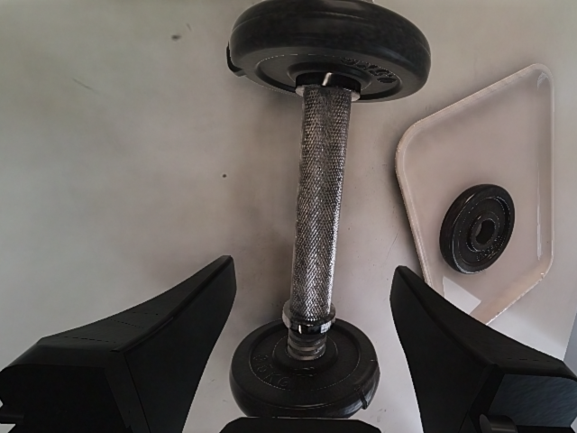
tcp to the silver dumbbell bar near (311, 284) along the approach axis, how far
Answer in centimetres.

1.2 centimetres

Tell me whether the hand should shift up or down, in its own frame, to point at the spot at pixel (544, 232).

Down

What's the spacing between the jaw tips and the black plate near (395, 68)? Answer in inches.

3.8 inches

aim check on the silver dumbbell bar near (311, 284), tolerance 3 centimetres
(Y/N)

Y

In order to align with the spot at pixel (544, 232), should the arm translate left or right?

Right

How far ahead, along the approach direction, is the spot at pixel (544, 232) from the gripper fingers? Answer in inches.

7.1 inches

